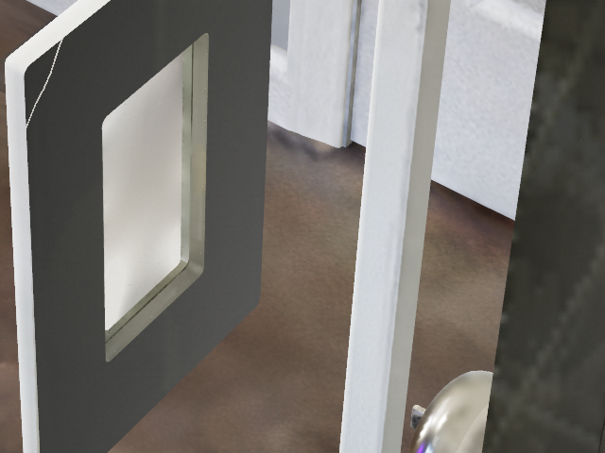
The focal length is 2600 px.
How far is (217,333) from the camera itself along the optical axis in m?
0.591

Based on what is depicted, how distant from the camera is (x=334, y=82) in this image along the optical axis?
2395 mm

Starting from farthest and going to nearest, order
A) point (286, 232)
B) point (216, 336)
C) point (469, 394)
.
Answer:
point (286, 232)
point (469, 394)
point (216, 336)

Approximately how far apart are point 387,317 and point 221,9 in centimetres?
17.9

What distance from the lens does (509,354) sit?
74.1 centimetres

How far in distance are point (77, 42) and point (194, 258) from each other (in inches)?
3.88

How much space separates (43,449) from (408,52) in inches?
5.76

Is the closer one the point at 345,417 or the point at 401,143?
the point at 401,143

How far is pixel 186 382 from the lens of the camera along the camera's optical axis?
7.268ft

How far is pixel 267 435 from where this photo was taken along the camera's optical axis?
2.176 m

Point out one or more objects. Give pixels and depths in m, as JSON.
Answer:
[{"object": "light switch", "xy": [121, 281], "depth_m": 0.547}]

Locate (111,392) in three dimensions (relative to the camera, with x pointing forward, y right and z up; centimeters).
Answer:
(55.7, -4.1, -3.6)

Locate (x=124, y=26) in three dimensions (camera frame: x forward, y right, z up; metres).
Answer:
(0.495, -0.034, 0.038)

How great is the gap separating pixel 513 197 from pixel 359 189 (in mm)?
147

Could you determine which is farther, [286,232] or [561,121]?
[286,232]

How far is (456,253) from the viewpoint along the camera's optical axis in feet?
7.702

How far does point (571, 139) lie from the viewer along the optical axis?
0.679 meters

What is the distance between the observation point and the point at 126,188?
0.531 metres
